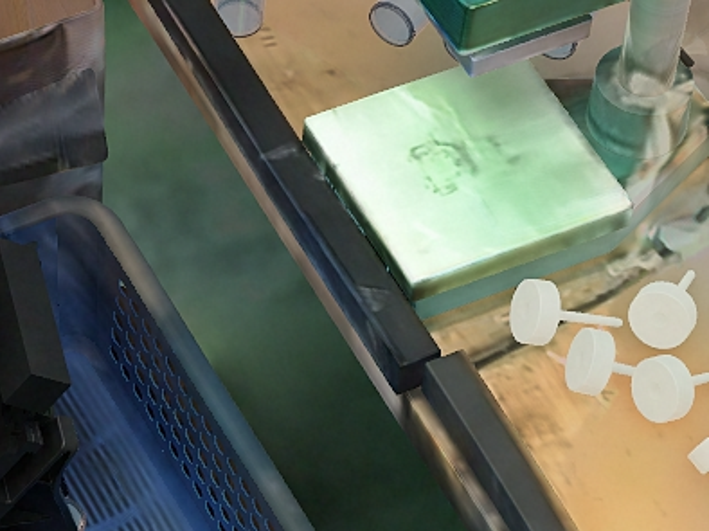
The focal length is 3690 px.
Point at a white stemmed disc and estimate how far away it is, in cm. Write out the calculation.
Pixel: (668, 312)
Endpoints: (628, 312), (696, 308)
Apparent size = sqrt((696 - 628)^2 + (312 - 308)^2) = 68 px
Physical size: about 3.5 cm
Distance from the camera = focal length * physical size / apparent size = 3690 * 3.5 / 68 = 189.9 cm
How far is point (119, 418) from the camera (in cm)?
213.0
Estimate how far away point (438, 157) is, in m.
1.94
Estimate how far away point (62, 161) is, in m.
2.12
